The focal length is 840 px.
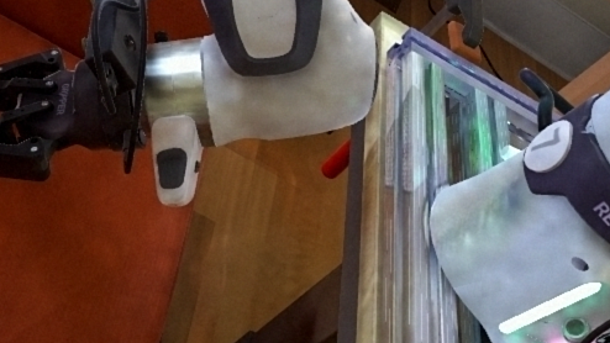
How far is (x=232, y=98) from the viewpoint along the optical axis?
2.040 ft

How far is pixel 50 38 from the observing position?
0.953 metres

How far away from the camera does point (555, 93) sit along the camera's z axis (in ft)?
2.617

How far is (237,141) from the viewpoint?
5.805 feet

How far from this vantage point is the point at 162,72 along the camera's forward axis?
24.32 inches

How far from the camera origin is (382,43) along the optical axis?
84.5 cm

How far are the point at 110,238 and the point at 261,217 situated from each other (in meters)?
0.861

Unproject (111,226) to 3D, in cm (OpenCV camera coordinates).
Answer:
(-19.8, 5.6, 84.2)

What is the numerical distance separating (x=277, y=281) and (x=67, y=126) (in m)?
1.029

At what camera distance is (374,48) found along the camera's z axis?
63.0 centimetres

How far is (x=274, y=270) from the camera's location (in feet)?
5.345

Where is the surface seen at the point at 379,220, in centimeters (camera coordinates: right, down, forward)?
(5.8, 3.9, 68.4)

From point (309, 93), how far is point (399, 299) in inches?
6.46

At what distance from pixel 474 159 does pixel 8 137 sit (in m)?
0.400

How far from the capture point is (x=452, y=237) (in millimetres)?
626

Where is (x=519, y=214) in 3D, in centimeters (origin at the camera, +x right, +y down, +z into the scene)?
(14.4, 2.8, 59.2)
